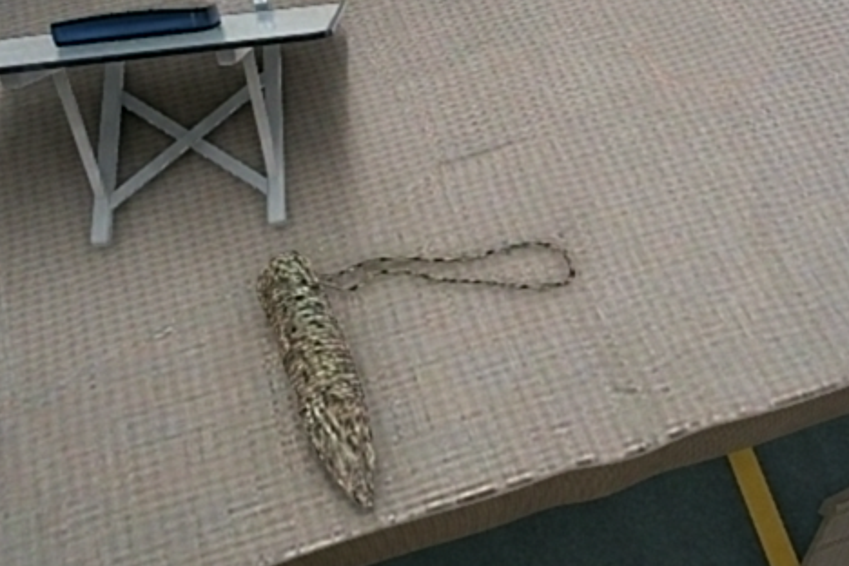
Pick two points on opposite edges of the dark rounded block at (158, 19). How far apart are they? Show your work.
Real span ≈ 11.5 cm
Opposite edges: (50, 31), (219, 13)
Apparent span = √((219 − 50)² + (31 − 13)²) = 170 px
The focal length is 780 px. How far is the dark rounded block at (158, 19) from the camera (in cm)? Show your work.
Depth = focal length × real span ÷ apparent span = 780 × 11.5 ÷ 170 = 52.8 cm
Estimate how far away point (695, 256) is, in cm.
62.3
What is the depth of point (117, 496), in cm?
54.0
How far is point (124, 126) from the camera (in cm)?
67.4
